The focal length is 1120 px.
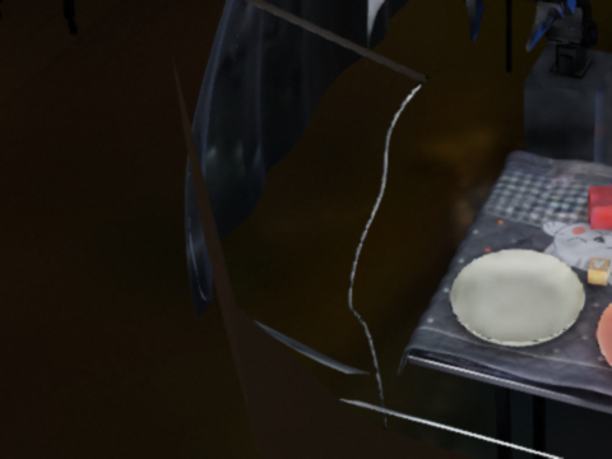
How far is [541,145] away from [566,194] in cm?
36.0

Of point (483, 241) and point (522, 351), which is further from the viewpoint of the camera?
point (483, 241)

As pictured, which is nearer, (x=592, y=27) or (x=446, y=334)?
(x=446, y=334)

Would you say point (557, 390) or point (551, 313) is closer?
point (557, 390)

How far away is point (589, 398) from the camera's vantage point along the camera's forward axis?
153.1 centimetres

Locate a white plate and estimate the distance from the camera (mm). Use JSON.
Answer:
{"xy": [501, 310], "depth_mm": 1667}

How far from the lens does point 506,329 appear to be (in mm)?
1637

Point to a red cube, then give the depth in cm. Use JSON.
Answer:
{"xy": [602, 199], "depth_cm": 175.1}

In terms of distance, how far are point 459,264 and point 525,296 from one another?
0.126 metres

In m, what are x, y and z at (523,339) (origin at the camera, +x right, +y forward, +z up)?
(0.316, 1.616, -0.160)

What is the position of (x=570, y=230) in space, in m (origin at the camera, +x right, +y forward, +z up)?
(0.424, 1.782, -0.001)

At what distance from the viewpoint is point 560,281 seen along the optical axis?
5.544 ft

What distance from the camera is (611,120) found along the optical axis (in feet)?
7.258

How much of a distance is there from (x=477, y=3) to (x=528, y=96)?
431 millimetres

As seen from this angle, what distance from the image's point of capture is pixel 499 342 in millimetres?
1592

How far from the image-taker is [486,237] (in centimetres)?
179.4

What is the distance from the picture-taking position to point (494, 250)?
177.0 centimetres

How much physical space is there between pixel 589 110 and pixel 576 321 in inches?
23.23

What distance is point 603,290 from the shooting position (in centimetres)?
167.4
